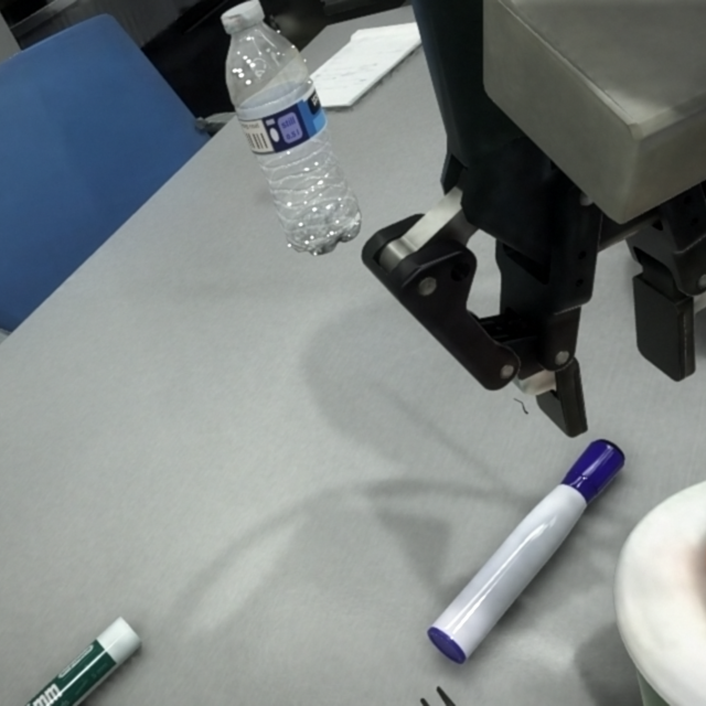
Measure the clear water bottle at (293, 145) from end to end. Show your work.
Real size ≈ 17.8 cm
Edges: (247, 28), (334, 249)
Size in pixels = sqrt((334 - 247)^2 + (249 - 28)^2) = 238 px
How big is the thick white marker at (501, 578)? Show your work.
Real size ≈ 9.7 cm
Edges: (441, 651), (576, 489)
Size in pixels = sqrt((576 - 441)^2 + (651 - 489)^2) = 211 px
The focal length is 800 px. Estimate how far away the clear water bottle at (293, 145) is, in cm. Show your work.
Depth = focal length * real size / size in pixels = 800 * 17.8 / 238 = 59.8 cm
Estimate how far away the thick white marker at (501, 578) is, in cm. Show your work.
Depth = focal length * real size / size in pixels = 800 * 9.7 / 211 = 36.8 cm
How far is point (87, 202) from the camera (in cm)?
116.9
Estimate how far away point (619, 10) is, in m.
0.110
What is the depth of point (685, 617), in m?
0.252
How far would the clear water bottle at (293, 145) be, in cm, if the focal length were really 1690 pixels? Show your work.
Depth = focal length * real size / size in pixels = 1690 * 17.8 / 238 = 126.4 cm
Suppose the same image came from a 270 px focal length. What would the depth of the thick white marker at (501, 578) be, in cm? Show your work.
Depth = focal length * real size / size in pixels = 270 * 9.7 / 211 = 12.4 cm
